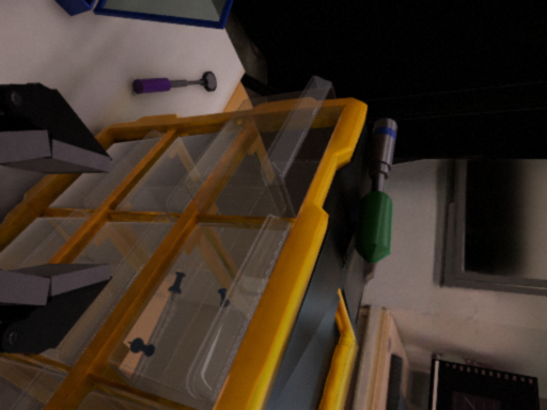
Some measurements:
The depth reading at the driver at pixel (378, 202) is 28.9 cm.
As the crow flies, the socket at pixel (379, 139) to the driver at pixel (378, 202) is 6.4 cm.
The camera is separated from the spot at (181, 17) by 40.4 cm.
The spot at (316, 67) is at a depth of 195.1 cm.
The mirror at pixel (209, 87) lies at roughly 63.9 cm from the camera.
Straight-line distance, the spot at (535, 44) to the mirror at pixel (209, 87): 150.1 cm.
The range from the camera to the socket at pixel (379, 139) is 32.4 cm.
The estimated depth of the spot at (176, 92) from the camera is 58.2 cm.
